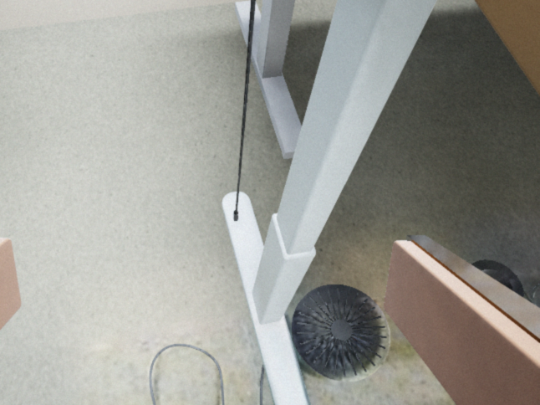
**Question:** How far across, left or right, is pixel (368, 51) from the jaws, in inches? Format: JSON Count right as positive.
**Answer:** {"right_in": 4.5}

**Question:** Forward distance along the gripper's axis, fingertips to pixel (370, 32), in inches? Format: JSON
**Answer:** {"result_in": 10.0}

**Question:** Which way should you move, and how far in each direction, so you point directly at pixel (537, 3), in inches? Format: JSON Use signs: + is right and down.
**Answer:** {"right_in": 4.6, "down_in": -2.5}

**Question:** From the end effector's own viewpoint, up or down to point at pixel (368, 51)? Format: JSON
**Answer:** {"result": "up"}

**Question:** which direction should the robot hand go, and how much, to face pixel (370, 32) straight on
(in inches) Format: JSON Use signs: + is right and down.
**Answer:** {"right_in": 4.4, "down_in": -2.8}

